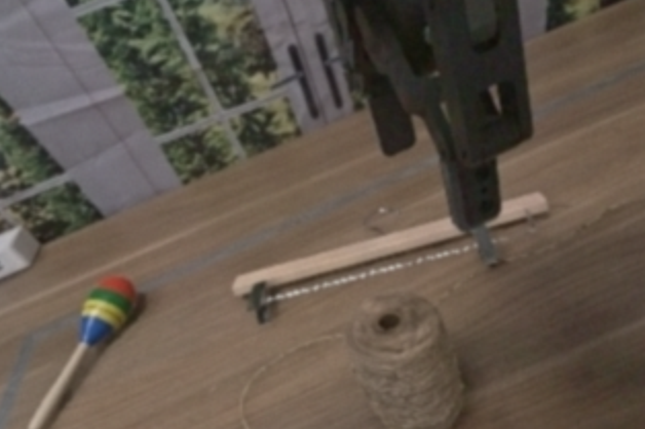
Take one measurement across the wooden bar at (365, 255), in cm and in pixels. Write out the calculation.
Actual size ≈ 35.2 cm
Edges: (233, 291), (548, 206)
Size in the image = sqrt((548 - 233)^2 + (291 - 206)^2) = 326 px
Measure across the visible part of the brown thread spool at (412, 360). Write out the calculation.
Actual size ≈ 6.6 cm
Edges: (357, 379), (451, 348)
Size in the image = sqrt((451 - 357)^2 + (379 - 348)^2) = 99 px
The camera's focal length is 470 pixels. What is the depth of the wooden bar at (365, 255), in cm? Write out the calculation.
Distance = focal length * actual size / size in the image = 470 * 35.2 / 326 = 50.7 cm
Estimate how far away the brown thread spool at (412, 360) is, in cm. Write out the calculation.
Distance = focal length * actual size / size in the image = 470 * 6.6 / 99 = 31.3 cm
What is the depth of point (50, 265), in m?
0.743
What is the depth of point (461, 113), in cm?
15.0
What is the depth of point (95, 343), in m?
0.536
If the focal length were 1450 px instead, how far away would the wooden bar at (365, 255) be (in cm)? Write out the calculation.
Distance = focal length * actual size / size in the image = 1450 * 35.2 / 326 = 156.6 cm
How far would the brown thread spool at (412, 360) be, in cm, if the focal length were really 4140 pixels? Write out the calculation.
Distance = focal length * actual size / size in the image = 4140 * 6.6 / 99 = 276.0 cm
